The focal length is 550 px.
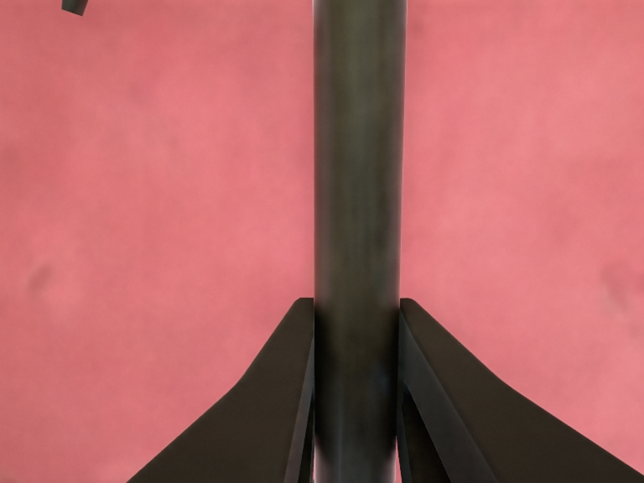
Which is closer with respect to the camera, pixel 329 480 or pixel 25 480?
pixel 329 480

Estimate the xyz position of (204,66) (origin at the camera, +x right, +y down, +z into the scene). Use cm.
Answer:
(-2.5, -3.7, 11.5)

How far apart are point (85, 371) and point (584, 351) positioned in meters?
0.117

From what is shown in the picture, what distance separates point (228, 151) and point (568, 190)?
2.93 inches

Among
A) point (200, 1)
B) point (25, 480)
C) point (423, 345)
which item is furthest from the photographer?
point (25, 480)

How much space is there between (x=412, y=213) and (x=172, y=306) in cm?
5.8

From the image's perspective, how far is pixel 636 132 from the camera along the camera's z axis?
118mm

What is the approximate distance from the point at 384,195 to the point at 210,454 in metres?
0.045

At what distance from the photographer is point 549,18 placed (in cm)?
11.3

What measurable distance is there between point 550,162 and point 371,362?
0.065 metres

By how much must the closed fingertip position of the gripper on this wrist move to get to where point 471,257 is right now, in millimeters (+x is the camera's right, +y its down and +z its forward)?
(28, -11, 25)

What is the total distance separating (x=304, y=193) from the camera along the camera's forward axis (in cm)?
12.1

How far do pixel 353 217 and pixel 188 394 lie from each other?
7.4 centimetres

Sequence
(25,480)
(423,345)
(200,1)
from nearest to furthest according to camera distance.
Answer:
(423,345) < (200,1) < (25,480)

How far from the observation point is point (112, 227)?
0.402ft

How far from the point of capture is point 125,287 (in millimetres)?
125

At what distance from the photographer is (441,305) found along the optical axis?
0.413 feet

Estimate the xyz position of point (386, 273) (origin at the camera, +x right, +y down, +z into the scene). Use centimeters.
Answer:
(1.0, 0.5, 8.3)

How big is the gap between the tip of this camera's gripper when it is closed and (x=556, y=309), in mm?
55

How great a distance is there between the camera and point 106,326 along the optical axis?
127 mm

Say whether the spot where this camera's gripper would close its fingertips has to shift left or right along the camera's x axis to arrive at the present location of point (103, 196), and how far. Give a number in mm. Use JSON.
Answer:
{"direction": "left", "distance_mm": 54}

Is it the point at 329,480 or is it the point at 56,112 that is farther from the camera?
the point at 56,112

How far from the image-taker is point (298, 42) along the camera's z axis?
11.4cm

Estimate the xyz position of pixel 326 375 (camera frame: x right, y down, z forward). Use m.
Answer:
(0.001, 0.021, 0.087)

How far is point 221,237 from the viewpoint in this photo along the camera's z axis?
0.123 m

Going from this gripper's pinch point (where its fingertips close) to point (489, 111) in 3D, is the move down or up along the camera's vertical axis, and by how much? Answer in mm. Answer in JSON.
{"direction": "up", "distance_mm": 43}

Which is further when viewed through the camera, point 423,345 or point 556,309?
point 556,309
